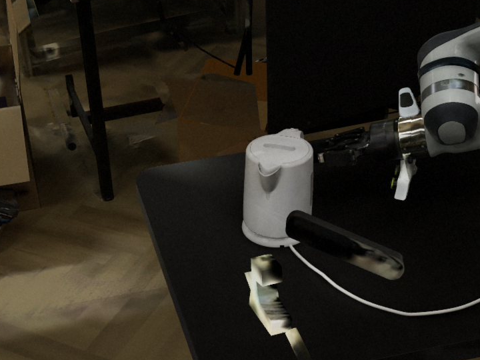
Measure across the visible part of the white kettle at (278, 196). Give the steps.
Actual size ≈ 19.9 cm
Opposite edges: (278, 132), (278, 238)
Apparent size = 238 - 132 = 106 px
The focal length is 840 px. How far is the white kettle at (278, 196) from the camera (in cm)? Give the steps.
Depth = focal length × actual size / apparent size = 840 × 19.9 / 106 = 157.7 cm
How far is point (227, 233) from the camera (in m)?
1.658
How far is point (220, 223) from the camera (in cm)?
168.6
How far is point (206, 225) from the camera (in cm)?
168.5
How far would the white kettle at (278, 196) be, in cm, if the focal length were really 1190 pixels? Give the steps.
Depth = focal length × actual size / apparent size = 1190 × 19.9 / 106 = 223.4 cm
